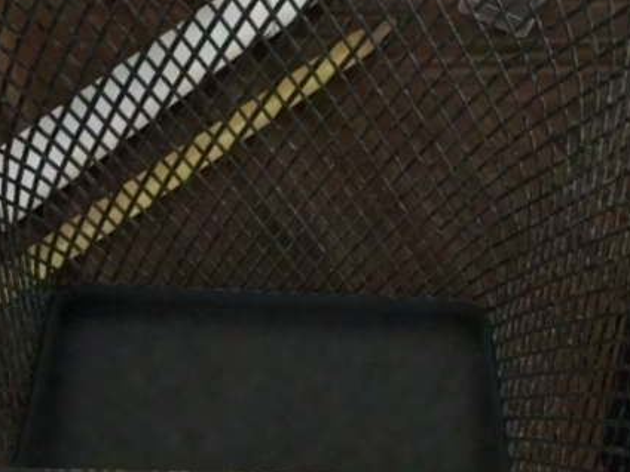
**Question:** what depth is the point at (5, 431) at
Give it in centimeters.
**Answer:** 13.3 cm

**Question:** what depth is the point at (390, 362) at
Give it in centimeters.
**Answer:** 15.3 cm

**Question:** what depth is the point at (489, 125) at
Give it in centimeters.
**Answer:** 25.8 cm

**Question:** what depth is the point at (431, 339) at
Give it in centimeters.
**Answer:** 15.5 cm

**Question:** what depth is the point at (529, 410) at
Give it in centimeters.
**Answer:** 20.8 cm

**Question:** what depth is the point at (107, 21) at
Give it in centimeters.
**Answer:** 12.2 cm

